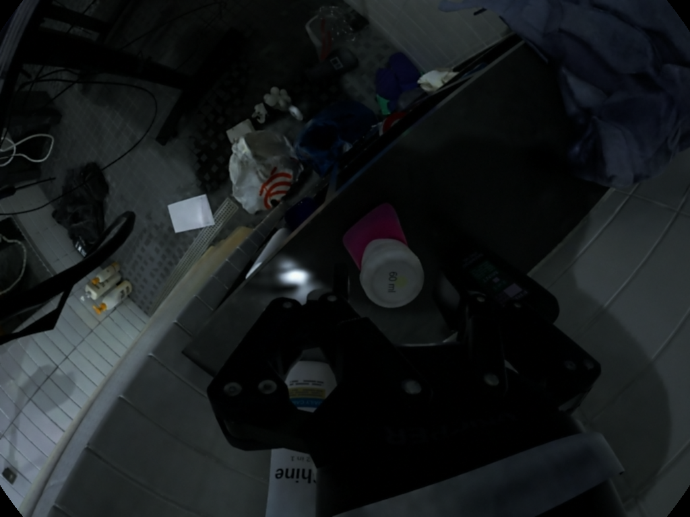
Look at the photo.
What's the depth to the white paper sheet @ x=195, y=211?

1156 millimeters

What depth would a depth sensor at the camera report for the blue plastic bag @ x=331, y=137?

950 millimeters

Compare the clear plastic bag @ x=319, y=28 with the point at x=388, y=262: which one is closer to the camera?

the point at x=388, y=262

Where along the depth axis is the white carrier bag @ x=267, y=177, counting from the camera?

908 millimeters

